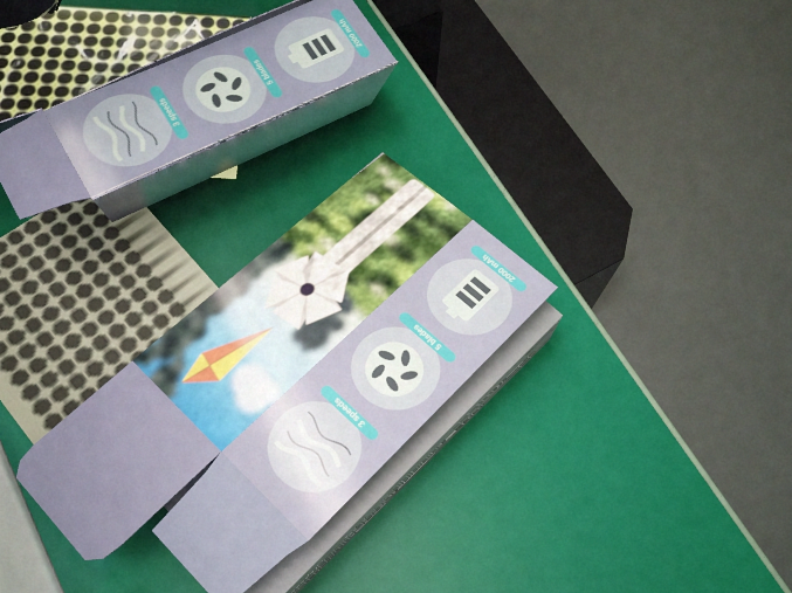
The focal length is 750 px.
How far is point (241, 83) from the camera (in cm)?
42.9
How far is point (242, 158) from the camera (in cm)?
48.2
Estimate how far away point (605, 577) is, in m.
0.42
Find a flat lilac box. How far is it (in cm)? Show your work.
Pixel: (393, 336)
Opposite edges: (92, 560), (481, 228)
Apparent span = √((481 - 92)² + (560 - 228)²) = 511 px
Actual span ≈ 26.3 cm
Depth = focal length × actual span / apparent span = 750 × 26.3 / 511 = 38.6 cm
